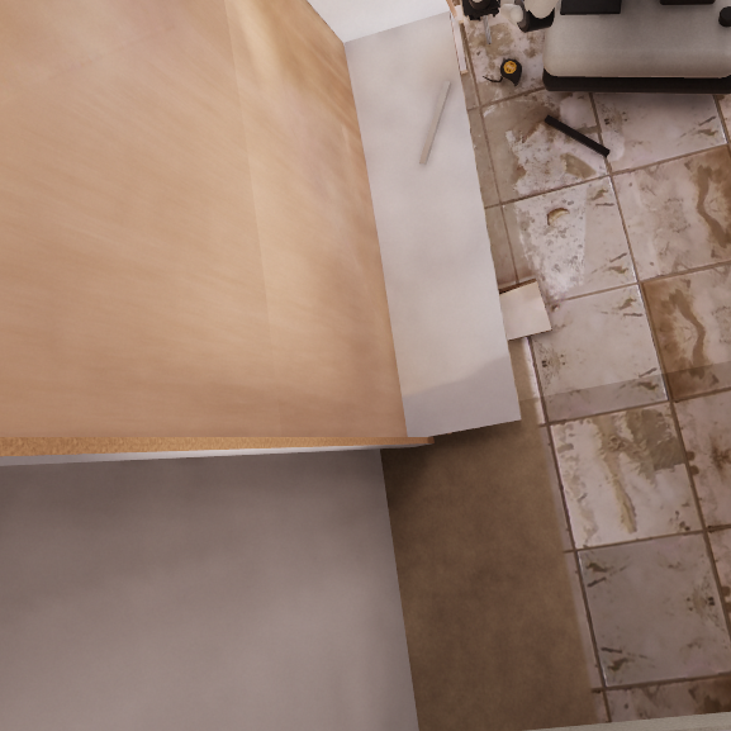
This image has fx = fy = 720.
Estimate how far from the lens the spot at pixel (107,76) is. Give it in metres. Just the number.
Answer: 0.95
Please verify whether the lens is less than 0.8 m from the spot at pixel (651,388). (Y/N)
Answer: N
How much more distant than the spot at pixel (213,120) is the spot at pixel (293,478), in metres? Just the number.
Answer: 0.26
